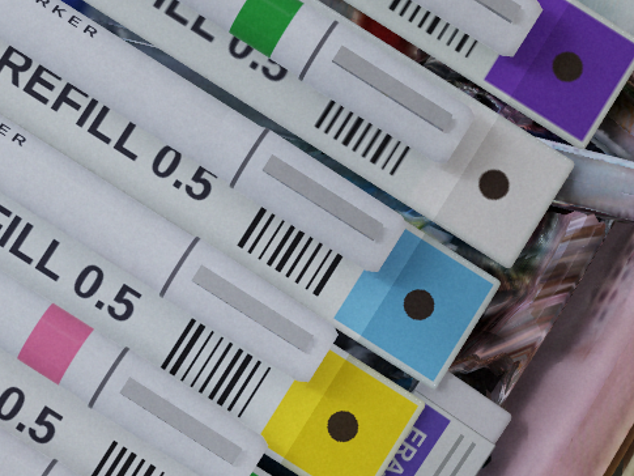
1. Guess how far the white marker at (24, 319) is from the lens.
56.2 centimetres
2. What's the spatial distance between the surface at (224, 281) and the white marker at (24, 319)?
4.0 centimetres
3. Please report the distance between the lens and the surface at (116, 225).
56.6 centimetres
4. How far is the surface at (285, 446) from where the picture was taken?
57.6 centimetres
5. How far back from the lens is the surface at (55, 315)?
56.4 centimetres
